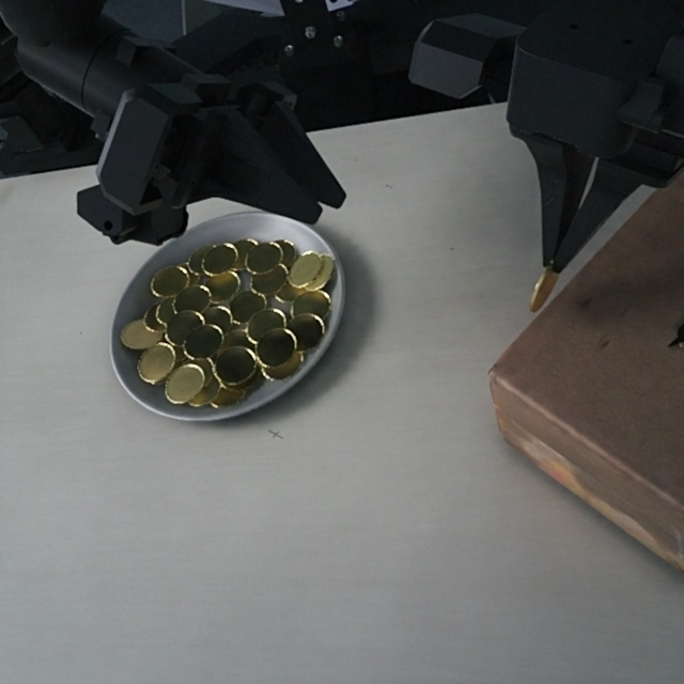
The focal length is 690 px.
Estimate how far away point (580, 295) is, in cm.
38.0
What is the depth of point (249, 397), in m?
0.523
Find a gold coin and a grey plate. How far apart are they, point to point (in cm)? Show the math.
Gold coin: pixel (537, 302), depth: about 36.0 cm
Grey plate: pixel (213, 228), depth: about 61.0 cm
Offset across the image: about 23.0 cm
Depth offset = 61.0 - 36.0 = 25.0 cm
Total distance = sqrt(offset across the image^2 + depth offset^2) = sqrt(23.0^2 + 25.0^2) = 34.0 cm
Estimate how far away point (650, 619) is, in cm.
38.5
